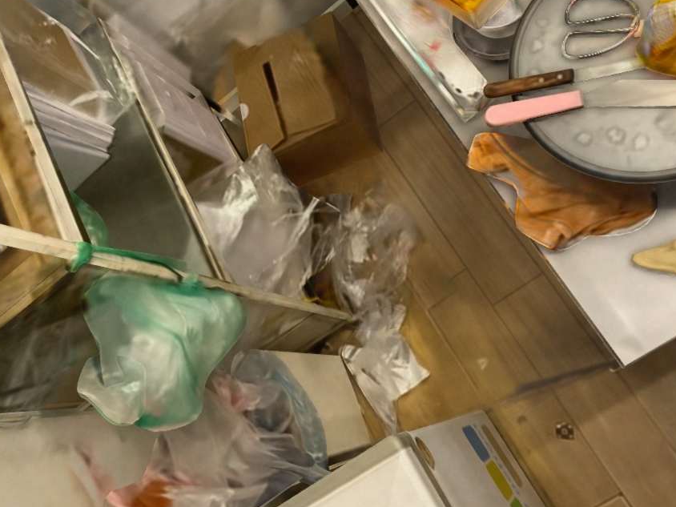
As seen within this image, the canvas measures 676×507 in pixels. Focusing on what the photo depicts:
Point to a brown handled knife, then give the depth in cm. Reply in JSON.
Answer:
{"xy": [582, 74], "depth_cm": 75.4}

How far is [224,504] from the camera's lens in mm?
1060

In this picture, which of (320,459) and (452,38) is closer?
(452,38)

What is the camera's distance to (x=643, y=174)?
70.9 centimetres

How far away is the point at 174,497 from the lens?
1.077 meters

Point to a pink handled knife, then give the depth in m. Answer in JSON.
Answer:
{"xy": [574, 101], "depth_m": 0.743}

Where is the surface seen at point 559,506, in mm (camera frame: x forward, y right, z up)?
(1521, 528, -603)

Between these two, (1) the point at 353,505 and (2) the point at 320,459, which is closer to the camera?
(1) the point at 353,505

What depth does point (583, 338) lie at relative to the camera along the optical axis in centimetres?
156.5

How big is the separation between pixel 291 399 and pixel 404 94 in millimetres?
989

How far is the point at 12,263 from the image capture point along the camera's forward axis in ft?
2.780

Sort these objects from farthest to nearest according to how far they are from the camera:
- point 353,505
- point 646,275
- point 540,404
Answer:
point 540,404, point 353,505, point 646,275

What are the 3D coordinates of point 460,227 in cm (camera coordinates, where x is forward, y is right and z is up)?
(172.4, 33.2, 7.0)

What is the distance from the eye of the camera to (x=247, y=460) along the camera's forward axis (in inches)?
43.62

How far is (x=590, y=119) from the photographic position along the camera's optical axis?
0.744 meters

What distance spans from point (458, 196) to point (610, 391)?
2.040 feet

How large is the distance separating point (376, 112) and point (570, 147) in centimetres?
117.8

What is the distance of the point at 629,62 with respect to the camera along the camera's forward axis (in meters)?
0.736

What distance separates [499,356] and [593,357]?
22.5cm
